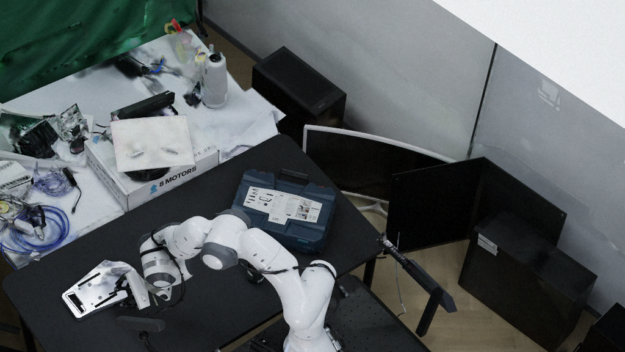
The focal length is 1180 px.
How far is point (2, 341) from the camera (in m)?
4.99
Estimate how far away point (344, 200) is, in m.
4.64
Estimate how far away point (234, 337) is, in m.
4.22
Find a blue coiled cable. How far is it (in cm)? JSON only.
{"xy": [49, 247], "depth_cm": 442.1}
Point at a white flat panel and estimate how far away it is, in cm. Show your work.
Position in the image: (130, 140)
Opposite edges: (113, 146), (191, 138)
Apparent span = √((191 − 113)² + (146 − 138)²) = 78 px
Real span ≈ 30.1 cm
Depth = focal length × real span ÷ apparent span = 1180 × 30.1 ÷ 78 = 455.4 cm
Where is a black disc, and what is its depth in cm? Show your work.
Position in the image: (149, 174)
Opposite edges: (130, 177), (167, 173)
Apparent span = √((167 − 130)² + (177 − 173)²) = 37 px
Real span ≈ 14.2 cm
Depth = focal length × real span ÷ apparent span = 1180 × 14.2 ÷ 37 = 452.9 cm
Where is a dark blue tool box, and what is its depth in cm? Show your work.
Position in the image: (270, 201)
Opposite edges: (235, 196), (331, 220)
Apparent span = √((331 − 235)² + (220 − 196)²) = 99 px
Real span ≈ 38.0 cm
Depth = focal length × real span ÷ apparent span = 1180 × 38.0 ÷ 99 = 452.9 cm
